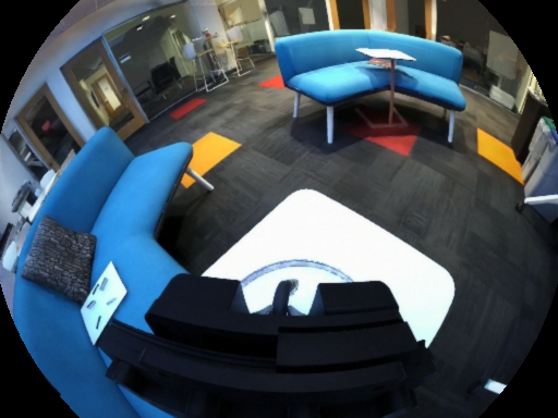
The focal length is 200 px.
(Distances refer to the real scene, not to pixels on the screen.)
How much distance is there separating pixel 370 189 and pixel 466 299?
2.823 feet

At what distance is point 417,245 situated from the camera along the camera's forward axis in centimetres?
84.5

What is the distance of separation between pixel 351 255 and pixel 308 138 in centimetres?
139.6

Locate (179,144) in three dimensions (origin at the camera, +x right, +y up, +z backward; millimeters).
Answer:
(-597, 388, -1044)

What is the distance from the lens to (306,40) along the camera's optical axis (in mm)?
1195

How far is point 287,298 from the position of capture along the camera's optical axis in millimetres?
140

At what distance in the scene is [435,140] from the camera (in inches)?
49.69

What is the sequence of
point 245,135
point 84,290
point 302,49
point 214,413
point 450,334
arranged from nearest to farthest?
point 214,413
point 84,290
point 450,334
point 302,49
point 245,135

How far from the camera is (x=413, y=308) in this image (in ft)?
0.72

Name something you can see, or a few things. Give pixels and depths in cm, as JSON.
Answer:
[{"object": "white board", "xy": [109, 287], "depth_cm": 51.1}, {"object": "grey patterned cushion", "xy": [68, 266], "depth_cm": 46.8}]

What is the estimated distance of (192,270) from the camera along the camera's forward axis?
103.1 centimetres

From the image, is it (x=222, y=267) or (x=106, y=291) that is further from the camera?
(x=106, y=291)

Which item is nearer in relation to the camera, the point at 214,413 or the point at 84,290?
the point at 214,413

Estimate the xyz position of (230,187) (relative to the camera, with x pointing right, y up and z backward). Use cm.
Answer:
(-34.1, 14.9, -136.4)

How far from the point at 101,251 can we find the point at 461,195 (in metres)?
2.07

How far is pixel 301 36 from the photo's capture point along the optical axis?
3.865 feet

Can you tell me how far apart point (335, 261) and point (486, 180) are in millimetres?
1682

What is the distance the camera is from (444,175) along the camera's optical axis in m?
1.05
